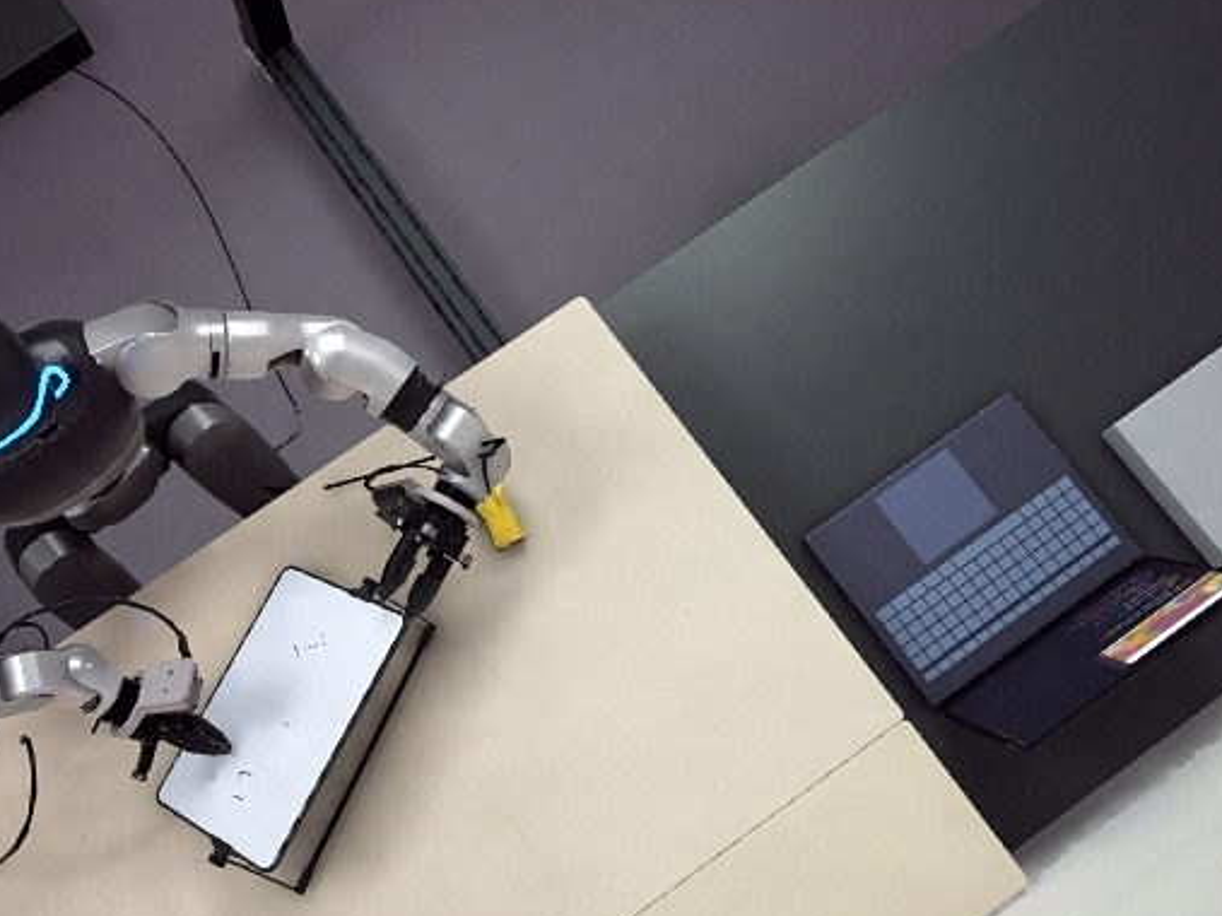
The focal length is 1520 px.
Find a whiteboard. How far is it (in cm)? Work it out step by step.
Pixel: (300, 635)
Edge pixels: (217, 867), (357, 588)
Size in pixels = sqrt((357 - 217)**2 + (867 - 588)**2) = 312 px
True size ~ 31.4 cm
Distance from the camera = focal length * true size / size in pixels = 1520 * 31.4 / 312 = 153.0 cm
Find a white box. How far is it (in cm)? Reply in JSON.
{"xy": [1206, 447], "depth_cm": 174.9}
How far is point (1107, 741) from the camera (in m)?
1.723
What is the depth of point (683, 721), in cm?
162.0
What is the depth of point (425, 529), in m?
1.518
